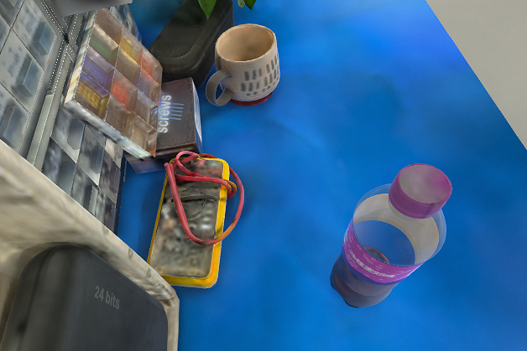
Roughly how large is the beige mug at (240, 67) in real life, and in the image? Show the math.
Physical size ~ 12.1 cm
Edge pixels: (237, 25), (244, 101)
Size in the image = sqrt((244 - 237)**2 + (101 - 25)**2) = 76 px
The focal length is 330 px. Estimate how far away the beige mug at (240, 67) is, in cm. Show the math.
Depth = focal length * physical size / size in the image = 330 * 12.1 / 76 = 52.5 cm
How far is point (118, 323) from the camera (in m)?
0.26
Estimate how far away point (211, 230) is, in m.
0.41
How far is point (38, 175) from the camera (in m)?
0.18
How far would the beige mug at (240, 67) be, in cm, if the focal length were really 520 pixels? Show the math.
Depth = focal length * physical size / size in the image = 520 * 12.1 / 76 = 82.8 cm
